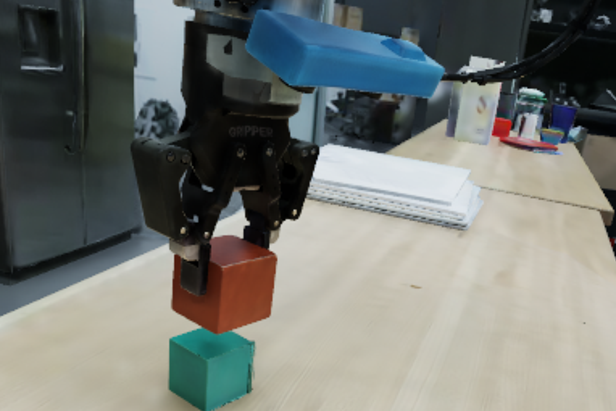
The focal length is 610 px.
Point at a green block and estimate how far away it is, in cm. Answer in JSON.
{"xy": [202, 358], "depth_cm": 43.8}
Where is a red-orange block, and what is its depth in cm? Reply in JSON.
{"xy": [252, 292], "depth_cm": 42.5}
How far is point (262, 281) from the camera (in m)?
0.430
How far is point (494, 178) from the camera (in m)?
1.556
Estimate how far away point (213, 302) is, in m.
0.406
